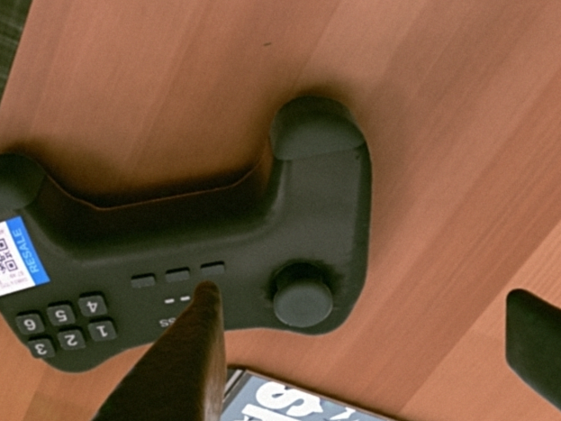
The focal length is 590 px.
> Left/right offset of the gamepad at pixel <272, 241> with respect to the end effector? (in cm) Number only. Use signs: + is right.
-1.7
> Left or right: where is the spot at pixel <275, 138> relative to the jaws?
left
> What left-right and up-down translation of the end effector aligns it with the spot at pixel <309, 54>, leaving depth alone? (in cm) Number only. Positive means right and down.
[-0.3, -7.1]
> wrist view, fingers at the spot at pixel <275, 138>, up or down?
up
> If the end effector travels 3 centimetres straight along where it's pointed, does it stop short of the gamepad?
yes
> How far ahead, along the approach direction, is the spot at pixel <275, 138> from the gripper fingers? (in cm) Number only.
7.2
